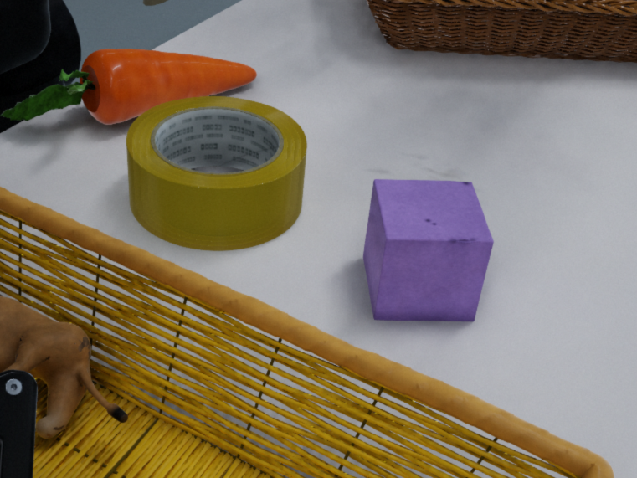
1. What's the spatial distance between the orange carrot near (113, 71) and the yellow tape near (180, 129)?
approx. 72 mm
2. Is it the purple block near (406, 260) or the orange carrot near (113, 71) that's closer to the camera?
the purple block
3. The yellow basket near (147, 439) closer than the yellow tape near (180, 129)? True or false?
true
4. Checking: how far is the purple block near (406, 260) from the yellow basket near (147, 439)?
approx. 163 mm
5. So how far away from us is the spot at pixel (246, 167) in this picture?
approx. 620 mm
